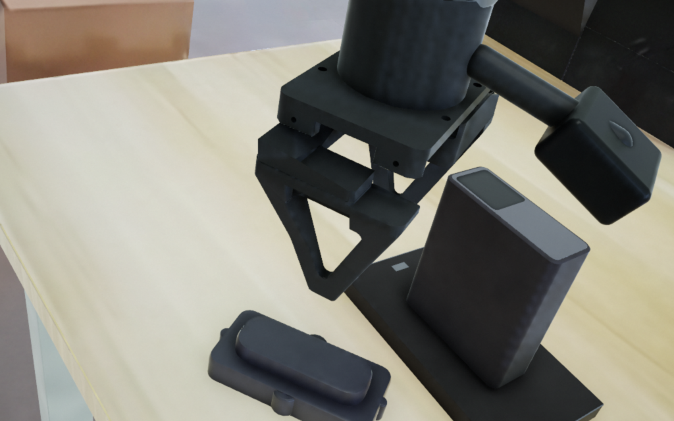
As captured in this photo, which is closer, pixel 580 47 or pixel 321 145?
pixel 321 145

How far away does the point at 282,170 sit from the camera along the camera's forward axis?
0.863 ft

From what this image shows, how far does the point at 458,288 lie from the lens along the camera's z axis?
0.40 m

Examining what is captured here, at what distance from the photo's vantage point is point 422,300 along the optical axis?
1.420 ft

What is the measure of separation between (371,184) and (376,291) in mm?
197

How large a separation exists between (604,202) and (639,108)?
605 mm

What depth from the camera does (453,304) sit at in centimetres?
40.9

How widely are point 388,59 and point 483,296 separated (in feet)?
0.60

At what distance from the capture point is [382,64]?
25.6 centimetres

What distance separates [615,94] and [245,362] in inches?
24.41

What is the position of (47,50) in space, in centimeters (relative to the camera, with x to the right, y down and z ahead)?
(-55.8, -30.7, 127.6)

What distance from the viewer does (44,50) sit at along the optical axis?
1.27 meters

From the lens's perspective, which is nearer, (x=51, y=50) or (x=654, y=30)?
(x=654, y=30)

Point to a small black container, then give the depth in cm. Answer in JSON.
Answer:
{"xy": [295, 386], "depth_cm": 37.4}

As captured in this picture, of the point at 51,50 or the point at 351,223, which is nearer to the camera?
the point at 351,223

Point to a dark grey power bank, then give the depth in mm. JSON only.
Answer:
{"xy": [501, 305], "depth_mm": 376}

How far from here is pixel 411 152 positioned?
0.24 meters

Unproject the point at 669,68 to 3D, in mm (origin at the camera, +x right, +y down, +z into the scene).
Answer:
(373, -159, 744)

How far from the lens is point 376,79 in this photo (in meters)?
0.26
